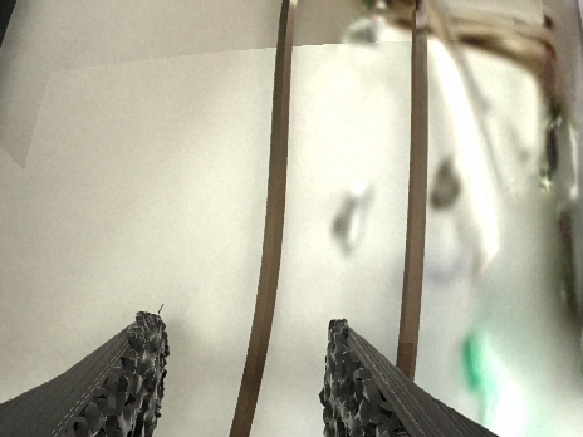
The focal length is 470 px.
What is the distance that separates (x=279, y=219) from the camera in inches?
4.25

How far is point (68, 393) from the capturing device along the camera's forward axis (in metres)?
0.055

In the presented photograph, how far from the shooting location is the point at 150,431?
0.086 metres

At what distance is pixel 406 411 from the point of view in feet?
0.195

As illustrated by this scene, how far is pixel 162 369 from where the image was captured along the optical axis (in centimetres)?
9.6

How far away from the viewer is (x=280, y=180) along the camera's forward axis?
11.0 centimetres

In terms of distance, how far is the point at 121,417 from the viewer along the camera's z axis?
0.209ft

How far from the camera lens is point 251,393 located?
0.322 feet
